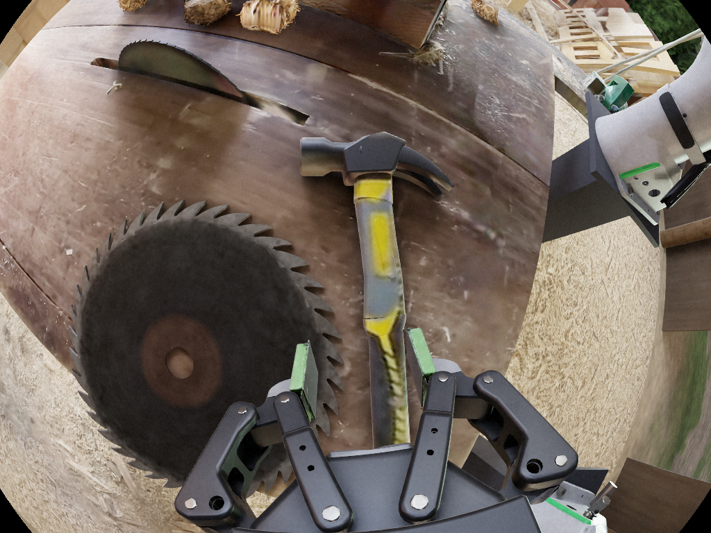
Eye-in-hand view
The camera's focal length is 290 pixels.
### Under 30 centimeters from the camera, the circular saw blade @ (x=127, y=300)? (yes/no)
Yes

